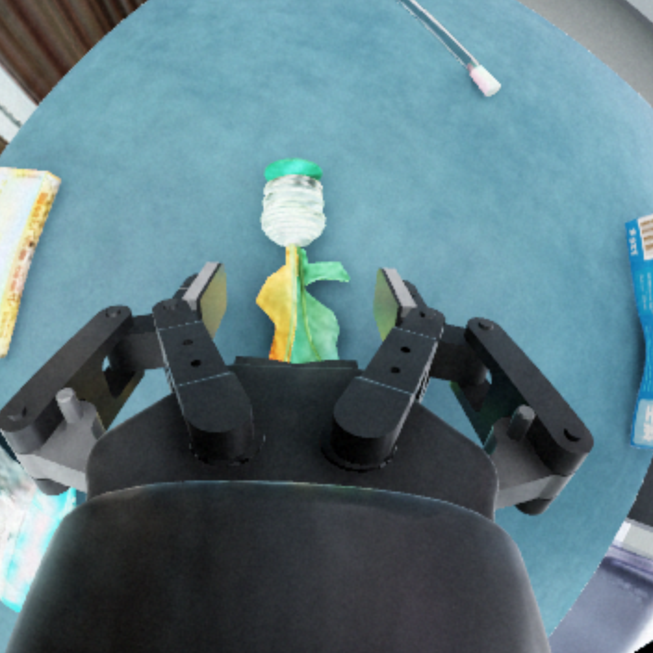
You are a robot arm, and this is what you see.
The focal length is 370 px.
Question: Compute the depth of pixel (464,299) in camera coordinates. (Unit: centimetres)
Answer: 24.1 cm.

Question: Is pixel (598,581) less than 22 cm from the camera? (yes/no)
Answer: No.

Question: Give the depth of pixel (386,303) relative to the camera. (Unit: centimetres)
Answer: 13.6 cm.

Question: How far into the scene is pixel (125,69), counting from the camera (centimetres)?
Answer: 23.8 cm.

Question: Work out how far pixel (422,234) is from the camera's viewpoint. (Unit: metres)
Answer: 0.243 m.

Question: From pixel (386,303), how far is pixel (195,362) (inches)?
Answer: 3.1 in.

